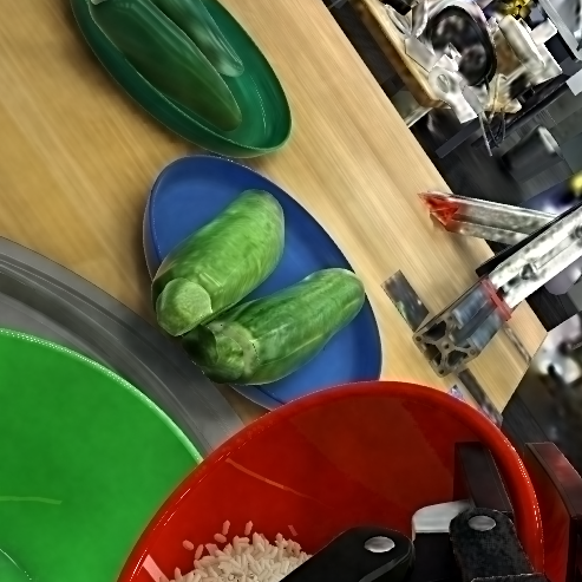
Say the move that gets the fingers lined up with the dark green vegetable at pixel column 168, row 73.
A) right by 5.9 inches, down by 4.9 inches
B) left by 5.9 inches, down by 4.9 inches
C) left by 5.9 inches, up by 4.9 inches
D) right by 5.9 inches, up by 4.9 inches
C
What's the distance between the gripper's fingertips and the green zucchini at pixel column 321, row 309?
A) 14.5 inches
B) 9.4 inches
B
